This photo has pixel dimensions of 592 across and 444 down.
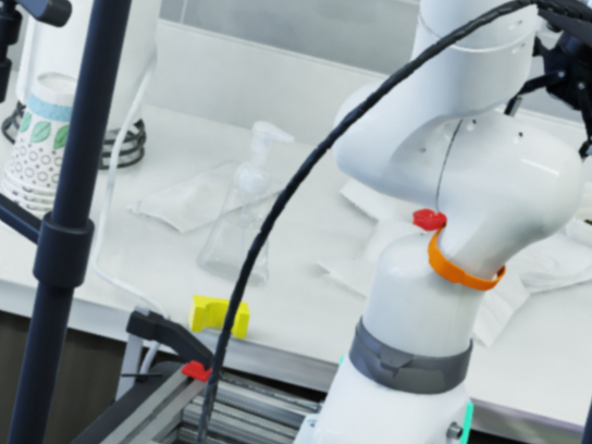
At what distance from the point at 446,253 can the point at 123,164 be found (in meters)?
0.802

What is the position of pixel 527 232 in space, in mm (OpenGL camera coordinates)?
(225, -10, -3761)

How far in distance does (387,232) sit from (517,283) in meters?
0.163

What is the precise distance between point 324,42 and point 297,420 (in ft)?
2.537

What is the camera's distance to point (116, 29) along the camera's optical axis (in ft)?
11.506

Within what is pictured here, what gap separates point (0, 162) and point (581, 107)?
72.9 centimetres

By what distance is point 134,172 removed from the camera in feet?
14.782

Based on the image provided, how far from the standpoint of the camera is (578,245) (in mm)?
4517

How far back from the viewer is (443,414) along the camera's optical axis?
3.851 metres

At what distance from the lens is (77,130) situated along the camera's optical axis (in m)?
3.546

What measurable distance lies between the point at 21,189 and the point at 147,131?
0.398 m

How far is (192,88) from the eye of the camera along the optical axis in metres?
4.693

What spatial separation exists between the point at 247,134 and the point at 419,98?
996mm

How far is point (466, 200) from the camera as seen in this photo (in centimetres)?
375.7

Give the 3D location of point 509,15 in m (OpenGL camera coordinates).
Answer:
(0.200, 0.193, -3.614)

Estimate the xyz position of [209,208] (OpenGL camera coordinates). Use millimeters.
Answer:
(-100, 16, -4446)

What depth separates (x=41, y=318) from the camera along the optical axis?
11.879 feet

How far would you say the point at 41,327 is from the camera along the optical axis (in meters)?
3.623
